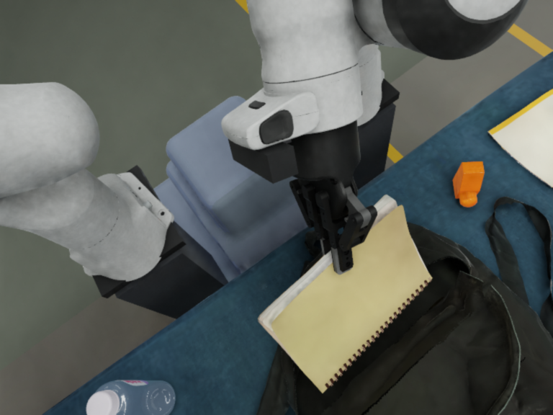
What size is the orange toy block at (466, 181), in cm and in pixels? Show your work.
True size ≈ 7.3 cm
Edges: (461, 204), (472, 162)
Size in pixels = √((472 − 461)² + (204 − 162)²) = 43 px
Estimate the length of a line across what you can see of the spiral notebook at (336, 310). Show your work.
True size ≈ 21.0 cm
Edges: (289, 356), (411, 239)
Size in pixels = √((411 − 289)² + (356 − 239)²) = 169 px
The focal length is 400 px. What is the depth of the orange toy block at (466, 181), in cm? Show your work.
Distance from the camera = focal length × true size / size in pixels = 400 × 7.3 / 43 = 67.9 cm
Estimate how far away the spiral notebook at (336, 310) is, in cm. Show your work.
Distance from the camera = focal length × true size / size in pixels = 400 × 21.0 / 169 = 49.7 cm
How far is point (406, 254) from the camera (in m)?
0.509
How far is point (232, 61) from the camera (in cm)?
195.0
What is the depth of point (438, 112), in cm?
165.2
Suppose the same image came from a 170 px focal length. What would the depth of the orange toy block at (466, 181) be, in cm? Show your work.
Distance from the camera = focal length × true size / size in pixels = 170 × 7.3 / 43 = 28.9 cm
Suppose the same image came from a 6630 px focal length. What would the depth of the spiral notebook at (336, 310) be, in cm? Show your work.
Distance from the camera = focal length × true size / size in pixels = 6630 × 21.0 / 169 = 823.8 cm
